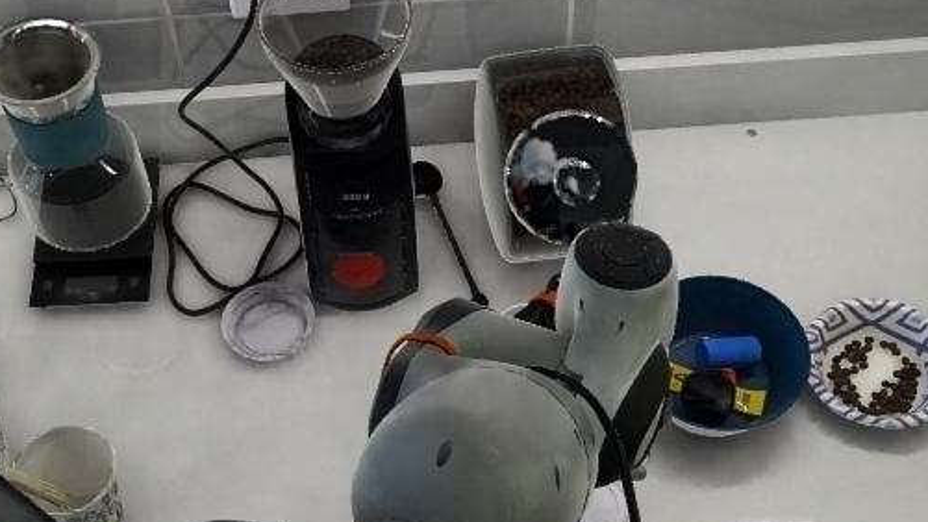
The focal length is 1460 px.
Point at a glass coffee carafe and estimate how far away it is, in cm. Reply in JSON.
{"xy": [75, 143], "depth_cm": 139.6}
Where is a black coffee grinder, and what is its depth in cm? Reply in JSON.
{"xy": [358, 113], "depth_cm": 132.4}
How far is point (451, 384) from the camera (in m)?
0.72
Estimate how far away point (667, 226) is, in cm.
156.2
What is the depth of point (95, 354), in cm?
146.3
